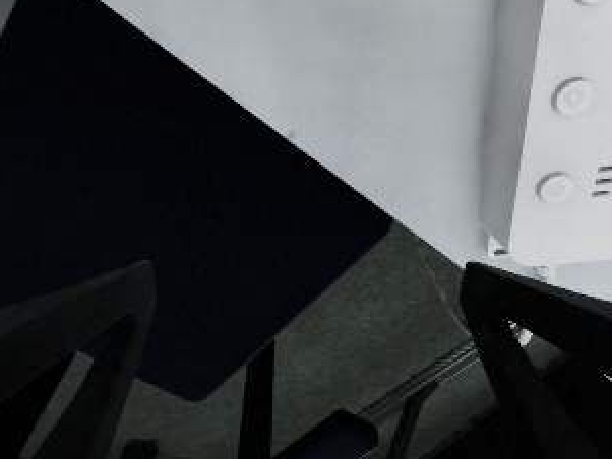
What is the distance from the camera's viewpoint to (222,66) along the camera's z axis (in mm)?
169

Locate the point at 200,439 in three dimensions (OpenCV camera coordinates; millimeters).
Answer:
(-406, 769, 1577)

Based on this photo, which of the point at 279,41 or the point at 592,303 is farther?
the point at 279,41

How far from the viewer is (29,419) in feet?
1.95

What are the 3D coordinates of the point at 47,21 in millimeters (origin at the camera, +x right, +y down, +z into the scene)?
(-251, -202, 335)

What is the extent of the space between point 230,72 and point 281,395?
1.42 meters

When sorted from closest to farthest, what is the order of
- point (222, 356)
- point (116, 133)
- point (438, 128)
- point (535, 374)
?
point (535, 374), point (438, 128), point (116, 133), point (222, 356)

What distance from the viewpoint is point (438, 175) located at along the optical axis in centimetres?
20.8

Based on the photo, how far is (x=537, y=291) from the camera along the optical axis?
84mm

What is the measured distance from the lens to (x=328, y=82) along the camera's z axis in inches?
6.92

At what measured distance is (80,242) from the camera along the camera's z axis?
0.49 m

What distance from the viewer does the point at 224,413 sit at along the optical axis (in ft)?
4.89

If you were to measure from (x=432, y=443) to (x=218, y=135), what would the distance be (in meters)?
1.62

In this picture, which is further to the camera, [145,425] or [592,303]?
[145,425]

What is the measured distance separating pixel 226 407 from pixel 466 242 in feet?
4.68

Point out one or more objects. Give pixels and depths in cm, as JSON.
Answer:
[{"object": "white power strip", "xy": [592, 126], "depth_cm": 16.2}]

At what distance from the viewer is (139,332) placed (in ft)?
0.34

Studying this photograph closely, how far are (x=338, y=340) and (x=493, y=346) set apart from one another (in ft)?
4.03
